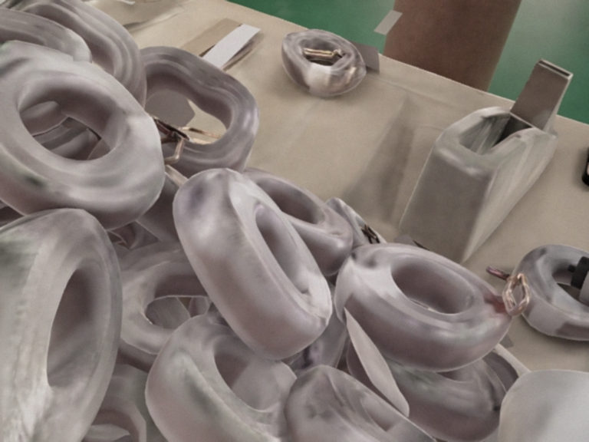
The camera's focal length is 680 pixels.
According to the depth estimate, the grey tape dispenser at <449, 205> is 55 cm from the camera.
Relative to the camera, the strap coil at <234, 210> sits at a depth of 29 cm.
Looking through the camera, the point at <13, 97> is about 30 cm away.
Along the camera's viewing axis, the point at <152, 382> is 28 cm out.
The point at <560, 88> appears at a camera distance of 65 cm.
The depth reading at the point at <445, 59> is 86 cm.
